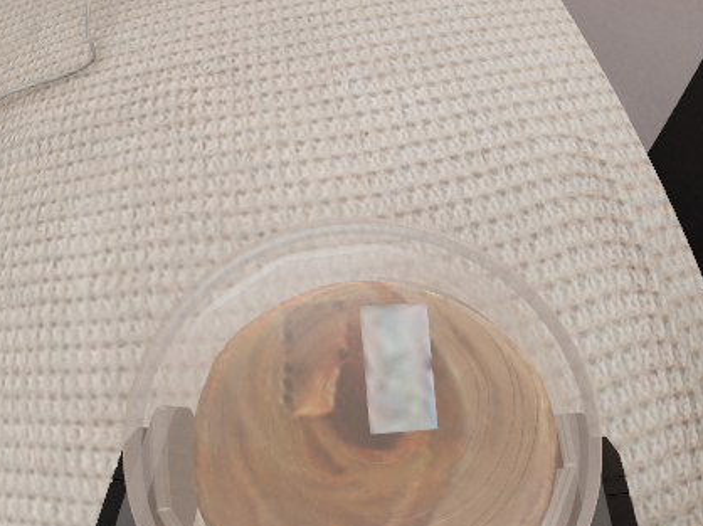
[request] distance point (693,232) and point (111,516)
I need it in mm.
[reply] 376 mm.
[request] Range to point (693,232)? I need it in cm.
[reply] 32.0 cm.
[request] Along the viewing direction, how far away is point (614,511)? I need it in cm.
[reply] 8.6 cm.
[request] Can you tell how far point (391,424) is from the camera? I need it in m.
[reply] 0.084 m.
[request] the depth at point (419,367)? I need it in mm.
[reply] 88 mm.
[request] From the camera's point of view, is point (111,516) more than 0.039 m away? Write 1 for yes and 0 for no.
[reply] 1
